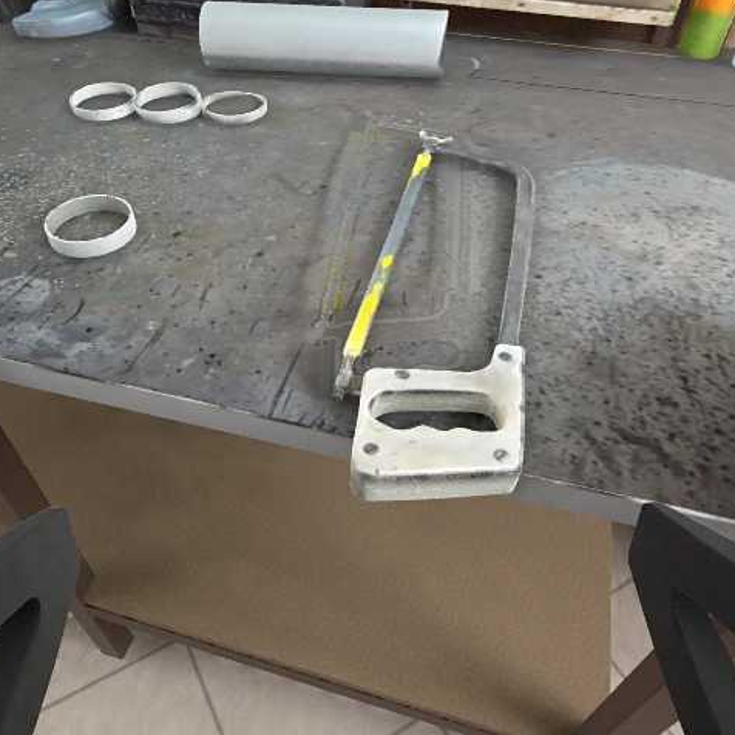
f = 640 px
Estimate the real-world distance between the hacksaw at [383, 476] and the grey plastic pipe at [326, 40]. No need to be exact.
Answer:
about 60 centimetres
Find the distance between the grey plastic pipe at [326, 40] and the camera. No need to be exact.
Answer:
about 76 centimetres
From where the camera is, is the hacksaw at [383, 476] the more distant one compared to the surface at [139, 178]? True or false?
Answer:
false
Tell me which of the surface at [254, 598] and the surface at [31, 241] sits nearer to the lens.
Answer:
the surface at [31, 241]
